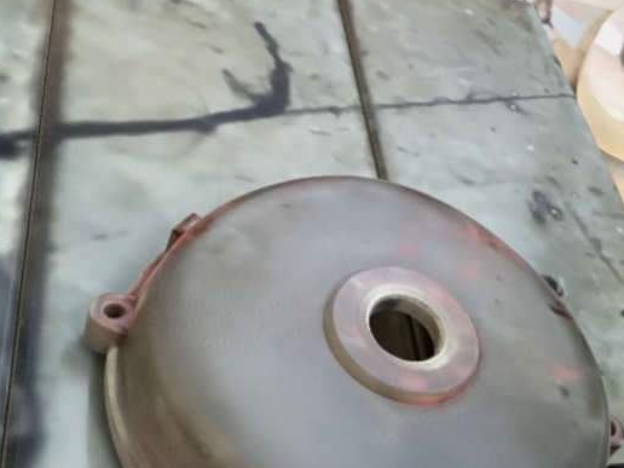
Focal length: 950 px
Looking at this photo, what's the depth of the surface at (300,207)?
roughly 17.9 in
Work out how far the surface at (399,22) is from the surface at (452,184).
roughly 6.8 in
what is distance of the surface at (589,62) to the camera
roughly 86.3 in
Is the surface at (584,69) nearer to the camera than the surface at (399,22), or the other way round?
the surface at (399,22)
How far into the scene is the surface at (439,298), counting from the camera?
roughly 16.9 in
Would you say the surface at (452,184) or the surface at (460,281) is farther from the camera?
the surface at (452,184)
Let me check the distance from the surface at (300,207) to the surface at (460,281).
roughly 3.3 in
